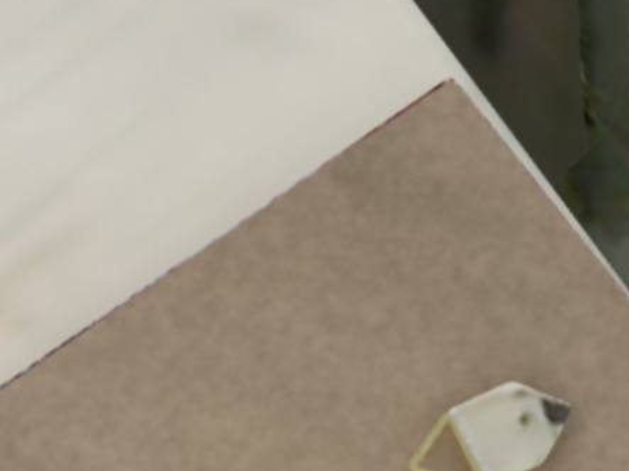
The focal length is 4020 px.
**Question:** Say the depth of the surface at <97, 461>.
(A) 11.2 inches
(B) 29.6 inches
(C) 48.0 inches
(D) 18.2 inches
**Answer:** B

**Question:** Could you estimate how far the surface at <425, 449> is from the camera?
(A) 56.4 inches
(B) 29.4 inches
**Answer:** B

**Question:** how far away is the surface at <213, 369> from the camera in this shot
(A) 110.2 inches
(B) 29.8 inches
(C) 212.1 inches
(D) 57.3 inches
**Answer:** B

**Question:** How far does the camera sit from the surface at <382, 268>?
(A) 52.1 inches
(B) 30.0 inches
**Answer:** B

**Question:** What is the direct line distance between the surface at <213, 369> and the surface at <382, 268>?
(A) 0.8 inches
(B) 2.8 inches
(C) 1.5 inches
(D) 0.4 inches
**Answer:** C

